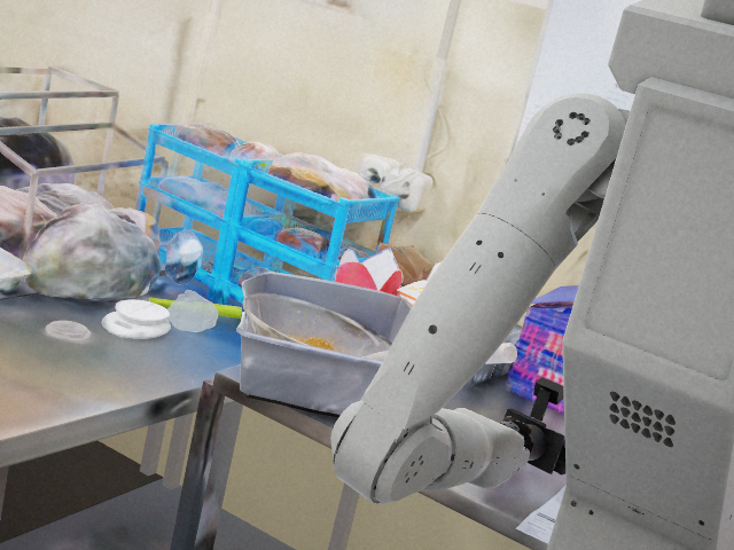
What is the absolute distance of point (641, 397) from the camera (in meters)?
1.15

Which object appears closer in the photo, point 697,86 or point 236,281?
point 697,86

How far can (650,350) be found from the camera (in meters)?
1.13

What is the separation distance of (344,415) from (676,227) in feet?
1.50

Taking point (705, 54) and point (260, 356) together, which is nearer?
point (705, 54)

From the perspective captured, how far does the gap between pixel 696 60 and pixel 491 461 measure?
0.70 m

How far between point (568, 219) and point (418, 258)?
46.34 inches

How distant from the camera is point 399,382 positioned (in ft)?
4.26

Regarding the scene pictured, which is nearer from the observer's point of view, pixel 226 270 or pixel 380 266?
pixel 380 266

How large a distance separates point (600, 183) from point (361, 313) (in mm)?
989

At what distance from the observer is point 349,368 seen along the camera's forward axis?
75.14 inches

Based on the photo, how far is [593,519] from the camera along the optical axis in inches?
53.51

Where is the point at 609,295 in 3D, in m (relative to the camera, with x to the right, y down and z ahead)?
(0.240, 0.020, 1.141)

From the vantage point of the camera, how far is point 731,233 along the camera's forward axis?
1071mm

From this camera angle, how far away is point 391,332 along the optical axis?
88.77 inches

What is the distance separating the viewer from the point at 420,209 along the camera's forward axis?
251.2 cm

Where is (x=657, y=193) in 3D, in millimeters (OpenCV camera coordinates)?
(278, -78, 1103)

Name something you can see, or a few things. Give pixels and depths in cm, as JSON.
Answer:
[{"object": "white round stacked discs", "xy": [142, 320], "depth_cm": 230.2}, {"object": "wall socket", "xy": [373, 167], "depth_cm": 253.5}]
